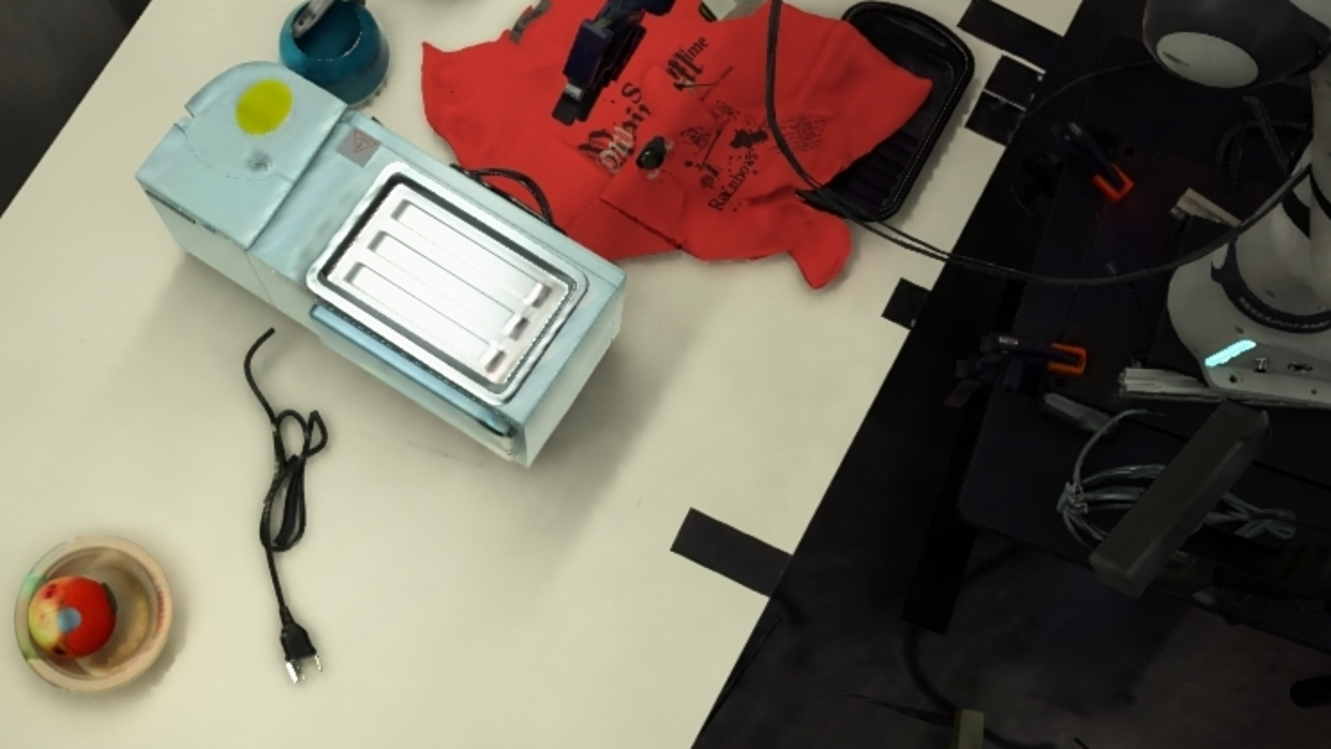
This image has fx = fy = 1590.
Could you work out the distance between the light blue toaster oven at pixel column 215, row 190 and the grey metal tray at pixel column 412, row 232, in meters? approx 0.19 m
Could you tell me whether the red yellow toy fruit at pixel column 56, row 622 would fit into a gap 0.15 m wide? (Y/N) Y
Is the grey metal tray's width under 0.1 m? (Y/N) N
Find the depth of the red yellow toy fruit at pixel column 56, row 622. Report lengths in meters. Close to 1.53 m.
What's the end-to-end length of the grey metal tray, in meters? About 0.23 m.
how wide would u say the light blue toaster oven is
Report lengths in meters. Roughly 0.21 m.
